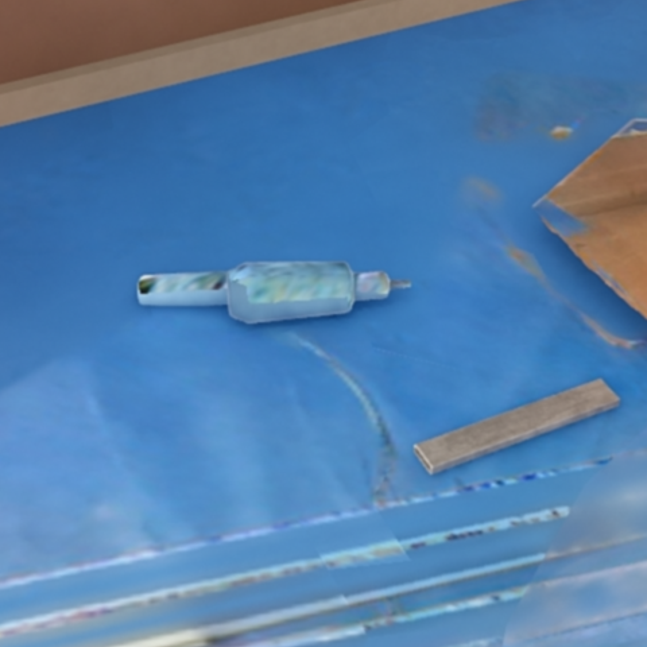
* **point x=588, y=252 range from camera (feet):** 5
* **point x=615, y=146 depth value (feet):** 6
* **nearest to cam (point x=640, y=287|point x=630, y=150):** point x=640, y=287
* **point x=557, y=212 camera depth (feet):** 5
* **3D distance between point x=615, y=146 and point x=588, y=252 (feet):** 1
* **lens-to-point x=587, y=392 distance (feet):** 5
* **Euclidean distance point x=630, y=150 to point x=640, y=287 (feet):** 1
